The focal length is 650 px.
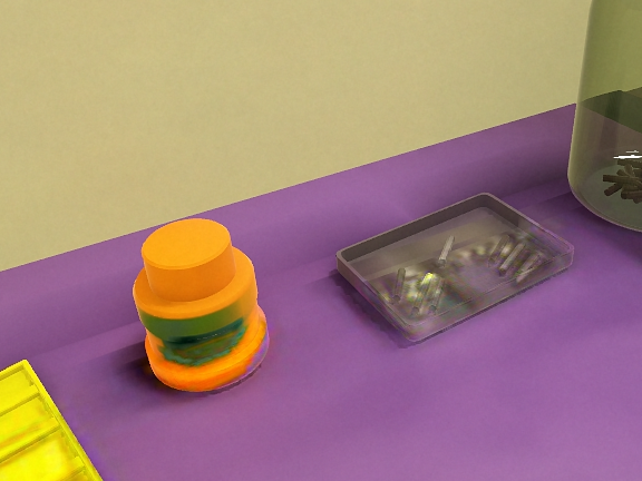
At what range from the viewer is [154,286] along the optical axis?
0.267 meters

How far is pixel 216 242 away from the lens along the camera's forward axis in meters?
0.269

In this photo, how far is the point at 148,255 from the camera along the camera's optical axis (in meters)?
0.265

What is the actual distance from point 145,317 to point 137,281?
19 millimetres

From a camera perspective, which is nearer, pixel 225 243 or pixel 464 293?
pixel 225 243

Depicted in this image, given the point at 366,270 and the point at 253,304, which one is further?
the point at 366,270

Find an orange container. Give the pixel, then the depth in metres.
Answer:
(185, 331), 0.263 metres

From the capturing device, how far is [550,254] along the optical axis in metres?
0.335

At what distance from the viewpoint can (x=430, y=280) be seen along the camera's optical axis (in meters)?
0.322

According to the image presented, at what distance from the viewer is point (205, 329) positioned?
264mm

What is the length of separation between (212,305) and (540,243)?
18.2 cm

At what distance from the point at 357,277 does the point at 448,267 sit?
0.050 meters

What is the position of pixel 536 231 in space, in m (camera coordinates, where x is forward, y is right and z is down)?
(0.345, 0.115, -0.005)

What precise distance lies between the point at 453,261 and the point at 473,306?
4.2 centimetres

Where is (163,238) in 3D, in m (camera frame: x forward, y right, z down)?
(0.274, -0.065, -0.001)

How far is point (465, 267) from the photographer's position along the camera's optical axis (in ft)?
1.091

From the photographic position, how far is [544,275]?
1.049 feet

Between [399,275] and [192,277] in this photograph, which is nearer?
[192,277]
